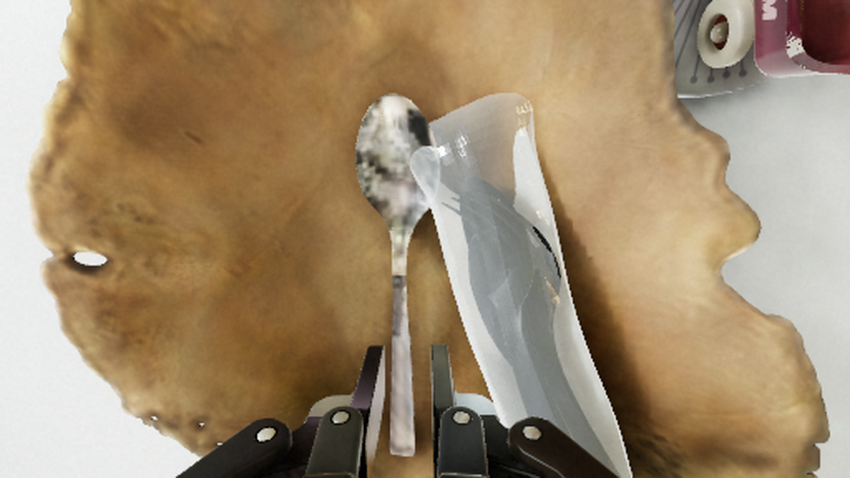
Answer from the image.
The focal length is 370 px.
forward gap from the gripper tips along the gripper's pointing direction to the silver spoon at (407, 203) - 0.9 in.
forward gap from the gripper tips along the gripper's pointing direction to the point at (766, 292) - 0.8 in.
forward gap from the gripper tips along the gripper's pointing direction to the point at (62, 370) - 2.2 in.
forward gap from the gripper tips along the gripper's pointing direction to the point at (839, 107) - 0.7 in.
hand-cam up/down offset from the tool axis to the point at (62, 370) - 1.6 in down.
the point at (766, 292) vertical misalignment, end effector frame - 0.9 in up.
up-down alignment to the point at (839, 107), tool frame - 4.0 in up.
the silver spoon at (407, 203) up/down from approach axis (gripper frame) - 2.5 in up.
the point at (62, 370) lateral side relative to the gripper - Left.
